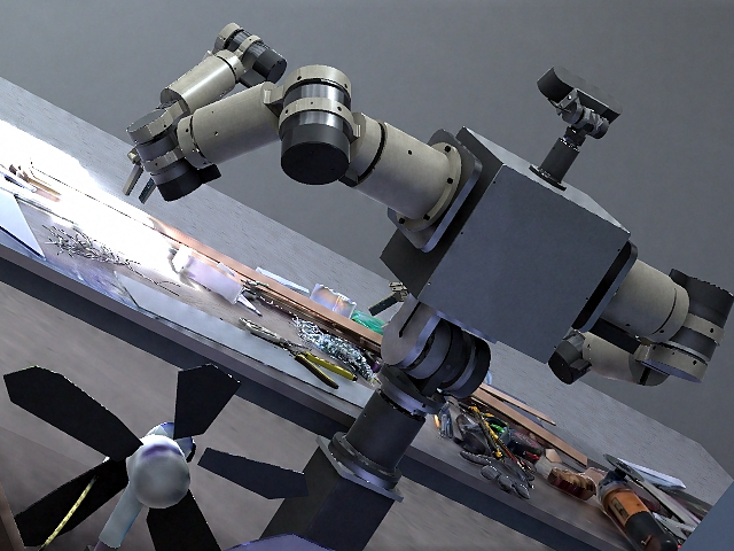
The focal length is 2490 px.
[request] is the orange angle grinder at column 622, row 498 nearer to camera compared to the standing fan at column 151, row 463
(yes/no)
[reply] No
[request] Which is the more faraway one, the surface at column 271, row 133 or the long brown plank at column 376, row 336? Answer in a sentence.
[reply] Of the surface at column 271, row 133 and the long brown plank at column 376, row 336, the one farther from the camera is the long brown plank at column 376, row 336.
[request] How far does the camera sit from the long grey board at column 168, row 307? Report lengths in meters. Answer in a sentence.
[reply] Along the camera's viewing axis, the long grey board at column 168, row 307 is 4.26 metres out.
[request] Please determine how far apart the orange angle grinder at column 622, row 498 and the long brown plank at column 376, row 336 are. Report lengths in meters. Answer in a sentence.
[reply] The 3D distance between the orange angle grinder at column 622, row 498 and the long brown plank at column 376, row 336 comes to 0.56 metres.
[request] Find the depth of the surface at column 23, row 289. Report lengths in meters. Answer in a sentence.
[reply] The surface at column 23, row 289 lies at roughly 4.08 metres from the camera.
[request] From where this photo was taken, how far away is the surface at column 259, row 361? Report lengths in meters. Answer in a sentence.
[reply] The depth of the surface at column 259, row 361 is 4.29 metres.
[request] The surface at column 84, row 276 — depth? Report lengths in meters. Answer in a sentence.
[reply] Along the camera's viewing axis, the surface at column 84, row 276 is 4.14 metres out.
